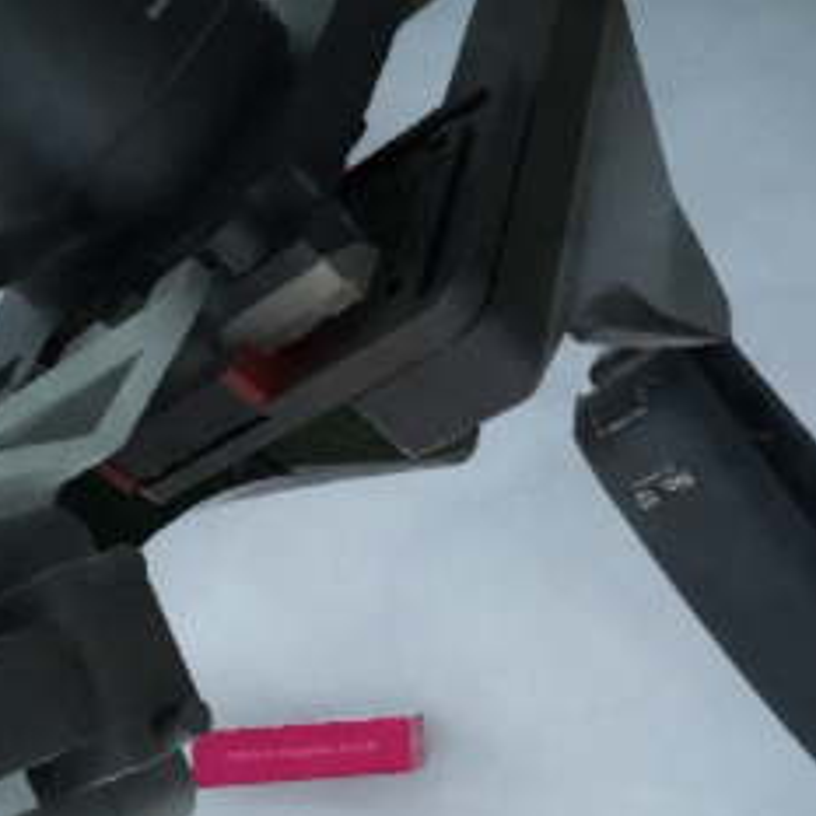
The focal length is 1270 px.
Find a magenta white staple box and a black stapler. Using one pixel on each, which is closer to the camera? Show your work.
Magenta white staple box: pixel (341, 758), depth: about 38.1 cm
Black stapler: pixel (716, 422), depth: about 27.8 cm
Depths: 27.8 < 38.1
Closer: black stapler
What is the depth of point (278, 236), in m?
0.149
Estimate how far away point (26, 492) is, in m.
0.140
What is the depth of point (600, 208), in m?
0.181
